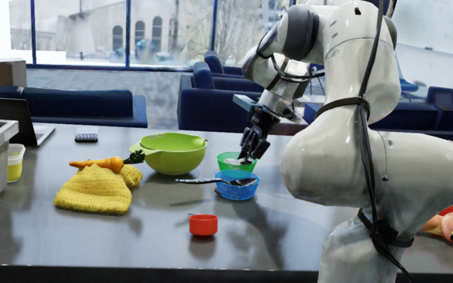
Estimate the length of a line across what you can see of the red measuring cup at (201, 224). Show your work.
True size ≈ 5.9 cm
Opposite edges: (189, 224), (217, 224)
Size in the image = 217 − 189 = 28 px
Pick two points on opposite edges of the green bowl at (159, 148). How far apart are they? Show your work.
True size ≈ 20.2 cm
Opposite edges: (129, 147), (203, 157)
Size in the image = √((203 − 129)² + (157 − 147)²) = 75 px
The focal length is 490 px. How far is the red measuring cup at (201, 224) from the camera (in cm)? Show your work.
Distance = focal length × true size / size in the image = 490 × 5.9 / 28 = 103.2 cm
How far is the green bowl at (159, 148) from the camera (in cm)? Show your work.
Distance = focal length × true size / size in the image = 490 × 20.2 / 75 = 132.0 cm
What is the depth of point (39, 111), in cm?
298.2
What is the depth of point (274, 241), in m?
1.05
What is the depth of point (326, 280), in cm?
71.2
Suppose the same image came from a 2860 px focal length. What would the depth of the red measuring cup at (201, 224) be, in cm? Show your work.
Distance = focal length × true size / size in the image = 2860 × 5.9 / 28 = 602.6 cm
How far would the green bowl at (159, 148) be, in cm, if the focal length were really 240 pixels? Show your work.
Distance = focal length × true size / size in the image = 240 × 20.2 / 75 = 64.6 cm
